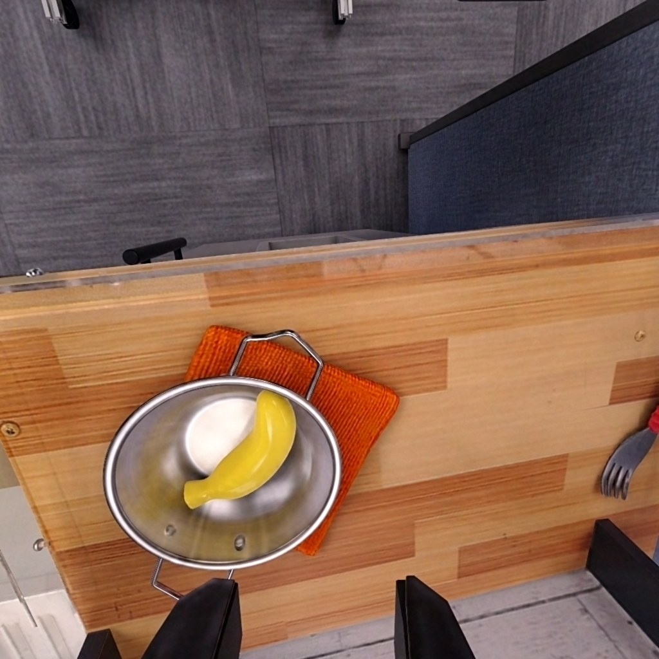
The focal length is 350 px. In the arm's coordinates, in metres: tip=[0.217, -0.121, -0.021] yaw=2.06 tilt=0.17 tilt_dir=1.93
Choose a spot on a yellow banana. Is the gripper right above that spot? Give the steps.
Yellow banana: at (254, 456)
Going straight down, the gripper lands at: (294, 433)
Error right in the image ≈ -0.019 m
Error up in the image ≈ -0.009 m
Image right, in the arm's axes = (cos(yaw), sin(yaw)) = (cos(2.06), sin(2.06)) = (-0.470, 0.883)
Image up, in the arm's axes = (-sin(yaw), cos(yaw)) = (-0.883, -0.470)
Move = error right × image right + error up × image up = -0.019 × (-0.470, 0.883) + (-0.009) × (-0.883, -0.470) = (0.017, -0.013) m
Target = tip + move = (0.217, -0.121) + (0.017, -0.013) = (0.234, -0.134) m
Length of the move = √(0.017² + (-0.013)²) = 0.021 m
Lined up (within 0.02 m)? 0.021 ≥ 0.02, so no
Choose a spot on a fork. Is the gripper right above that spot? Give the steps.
Fork: at (634, 453)
Going straight down, the gripper lands at: (294, 433)
Error right in the image ≈ 0.225 m
Error up in the image ≈ -0.056 m
Image right, in the arm's axes = (cos(yaw), sin(yaw)) = (cos(2.06), sin(2.06)) = (-0.470, 0.883)
Image up, in the arm's axes = (-sin(yaw), cos(yaw)) = (-0.883, -0.470)
Move = error right × image right + error up × image up = 0.225 × (-0.470, 0.883) + (-0.056) × (-0.883, -0.470) = (-0.056, 0.225) m
Target = tip + move = (0.217, -0.121) + (-0.056, 0.225) = (0.161, 0.104) m
Length of the move = √((-0.056)² + 0.225²) = 0.232 m
Lined up (within 0.02 m)? 0.232 ≥ 0.02, so no
